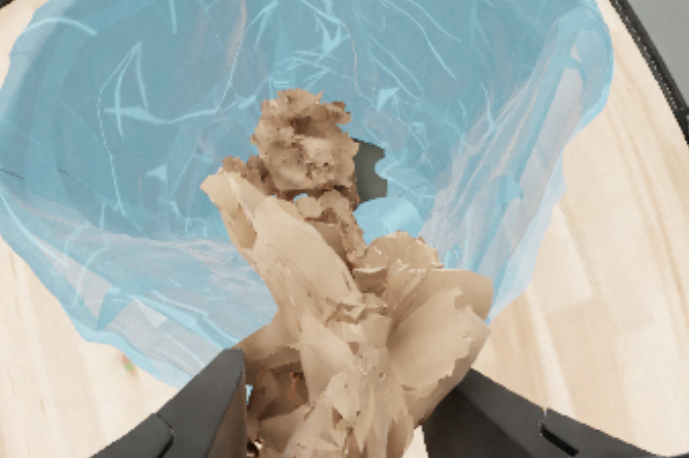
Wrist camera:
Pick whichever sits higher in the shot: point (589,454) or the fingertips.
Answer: The fingertips.
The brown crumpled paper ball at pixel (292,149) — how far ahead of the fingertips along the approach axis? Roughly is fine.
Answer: ~25 cm.
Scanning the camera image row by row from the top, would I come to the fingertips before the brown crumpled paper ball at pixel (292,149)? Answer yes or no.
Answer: No.
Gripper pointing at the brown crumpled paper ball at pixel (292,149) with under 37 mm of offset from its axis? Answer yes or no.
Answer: Yes.
